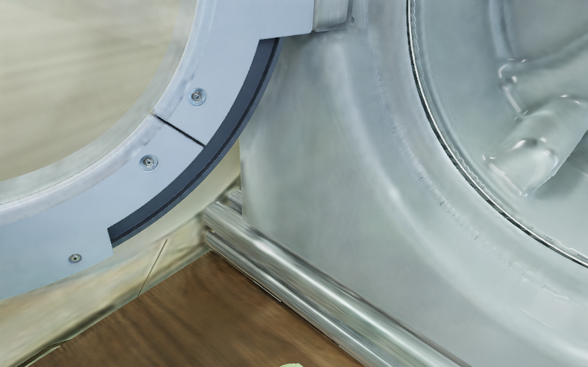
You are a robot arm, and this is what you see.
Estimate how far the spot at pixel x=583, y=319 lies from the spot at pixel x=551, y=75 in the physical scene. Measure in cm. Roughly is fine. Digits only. 12
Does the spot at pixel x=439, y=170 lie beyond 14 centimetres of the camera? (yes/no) Yes.
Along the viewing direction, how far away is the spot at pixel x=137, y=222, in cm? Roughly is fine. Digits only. 16
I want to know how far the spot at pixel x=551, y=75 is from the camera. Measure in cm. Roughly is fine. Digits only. 20
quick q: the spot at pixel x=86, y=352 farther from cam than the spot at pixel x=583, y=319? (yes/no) Yes.
